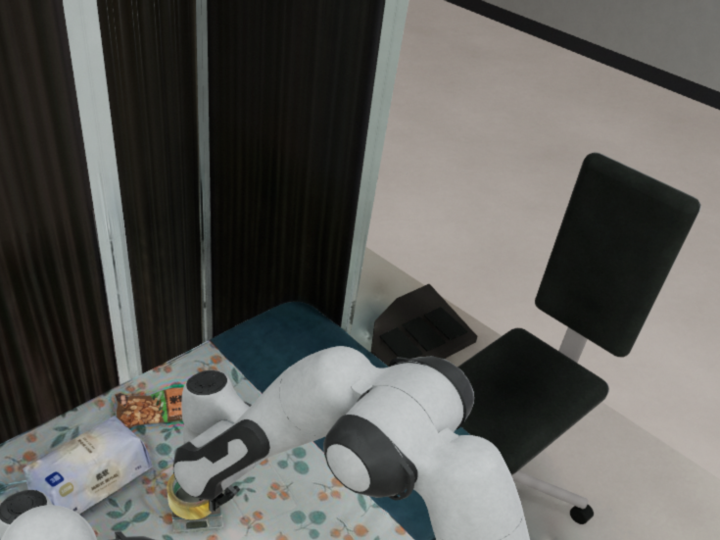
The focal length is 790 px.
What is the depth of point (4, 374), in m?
1.840
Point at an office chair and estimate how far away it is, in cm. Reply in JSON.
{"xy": [610, 285], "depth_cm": 207.0}
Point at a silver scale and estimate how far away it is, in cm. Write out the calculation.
Location: (217, 520)
Opposite edges: (172, 522), (222, 517)
Span in pixels = √((222 - 172)² + (522 - 517)²) = 50 px
True span ≈ 9.8 cm
Depth = focal length × true span / span in pixels = 790 × 9.8 / 50 = 154.8 cm
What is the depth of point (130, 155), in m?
1.699
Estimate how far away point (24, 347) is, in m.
1.823
